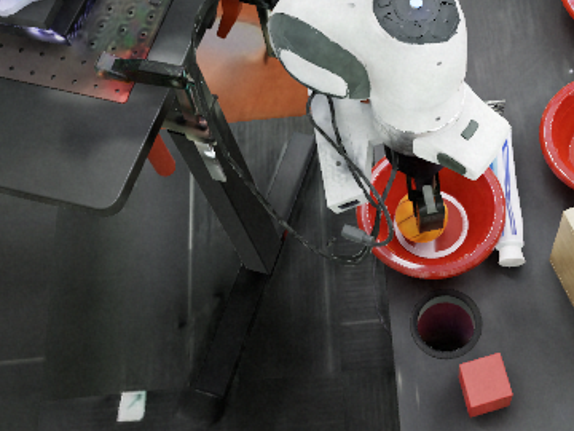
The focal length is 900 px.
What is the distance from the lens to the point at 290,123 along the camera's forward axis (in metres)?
2.022

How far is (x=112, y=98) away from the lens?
981 millimetres

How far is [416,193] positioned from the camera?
943 mm

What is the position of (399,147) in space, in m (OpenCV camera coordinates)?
(0.107, -0.064, 0.837)

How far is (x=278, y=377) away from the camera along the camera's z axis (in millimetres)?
1782

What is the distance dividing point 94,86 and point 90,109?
0.028 meters

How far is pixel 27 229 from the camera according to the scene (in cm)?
199.7

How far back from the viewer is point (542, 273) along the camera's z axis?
1042 millimetres

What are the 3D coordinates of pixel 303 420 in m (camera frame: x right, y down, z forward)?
(0.037, 0.391, 1.740)

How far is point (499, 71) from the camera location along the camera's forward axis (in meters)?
1.167

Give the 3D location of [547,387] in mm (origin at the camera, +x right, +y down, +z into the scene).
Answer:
(294, 192, 987)

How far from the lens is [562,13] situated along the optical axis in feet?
3.914

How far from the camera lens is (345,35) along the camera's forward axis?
2.423ft
